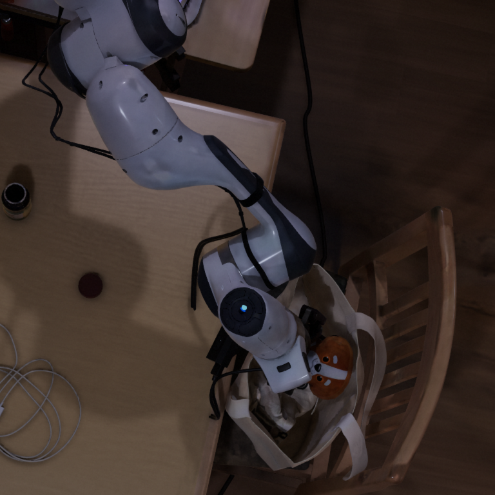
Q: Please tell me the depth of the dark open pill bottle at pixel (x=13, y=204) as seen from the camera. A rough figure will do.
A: 2.4 metres
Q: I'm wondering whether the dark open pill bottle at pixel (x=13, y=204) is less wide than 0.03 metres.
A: No
